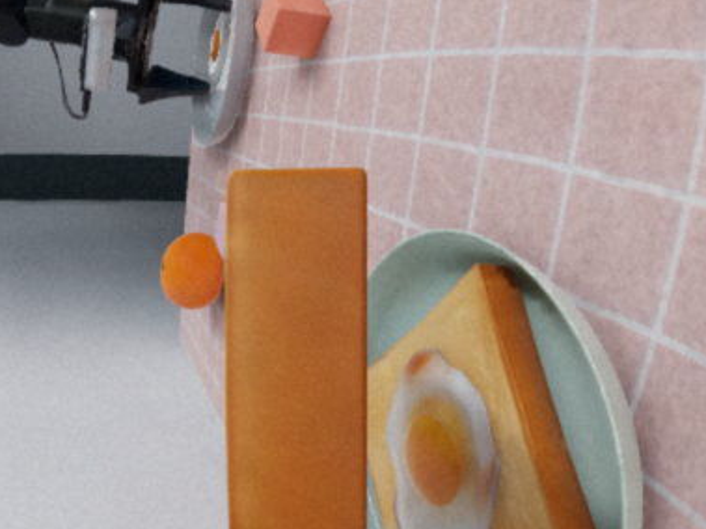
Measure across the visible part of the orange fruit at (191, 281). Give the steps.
True size ≈ 7.2 cm
Edges: (191, 232), (191, 309)
Size in the image = 309 - 232 = 77 px
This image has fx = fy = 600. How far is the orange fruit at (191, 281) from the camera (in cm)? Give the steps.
Distance = focal length * true size / size in the image = 600 * 7.2 / 77 = 56.1 cm
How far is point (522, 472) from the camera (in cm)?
17.6
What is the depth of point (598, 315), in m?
0.17
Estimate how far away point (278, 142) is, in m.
0.42
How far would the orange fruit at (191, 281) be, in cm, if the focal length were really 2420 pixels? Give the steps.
Distance = focal length * true size / size in the image = 2420 * 7.2 / 77 = 226.3 cm
